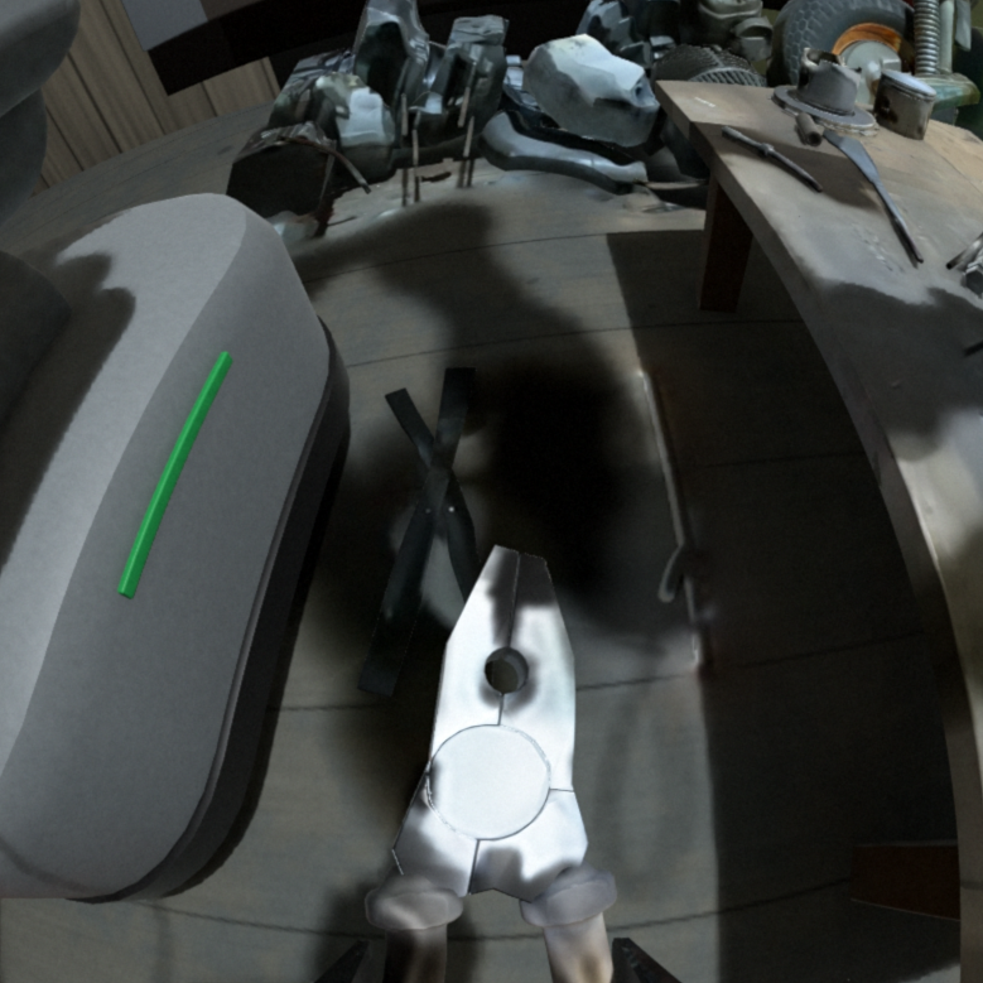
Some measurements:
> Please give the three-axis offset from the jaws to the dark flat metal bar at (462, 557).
17 millimetres left; 82 millimetres up; 371 millimetres forward
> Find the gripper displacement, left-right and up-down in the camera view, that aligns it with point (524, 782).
5 millimetres right; 35 millimetres up
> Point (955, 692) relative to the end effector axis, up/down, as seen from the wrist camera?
25 millimetres up
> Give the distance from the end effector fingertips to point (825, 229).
390 millimetres
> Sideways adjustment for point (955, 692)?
177 millimetres right
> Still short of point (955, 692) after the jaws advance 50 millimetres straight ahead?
yes
